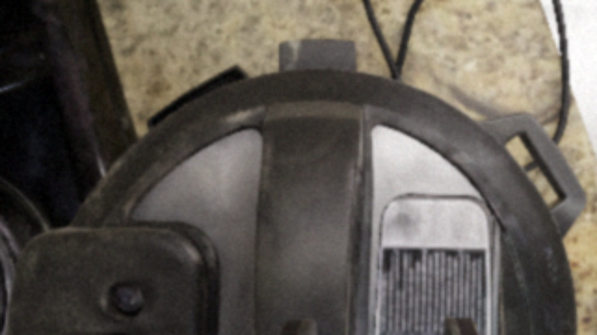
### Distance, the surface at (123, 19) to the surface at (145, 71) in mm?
55 millimetres

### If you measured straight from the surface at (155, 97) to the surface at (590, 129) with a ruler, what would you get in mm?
481 millimetres

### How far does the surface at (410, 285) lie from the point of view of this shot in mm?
194 millimetres

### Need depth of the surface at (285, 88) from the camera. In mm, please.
213 millimetres

